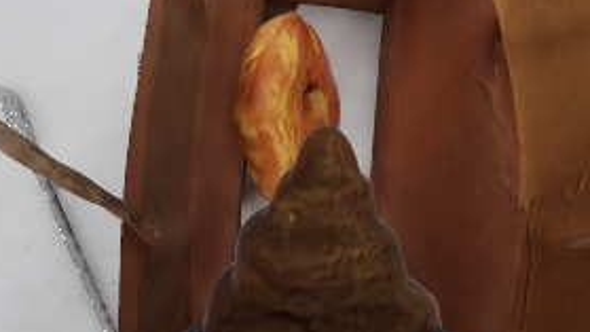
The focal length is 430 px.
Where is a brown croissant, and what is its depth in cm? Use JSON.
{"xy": [290, 318], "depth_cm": 10.1}
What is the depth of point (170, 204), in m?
0.149
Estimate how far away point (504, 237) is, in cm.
18.4
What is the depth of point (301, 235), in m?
0.110
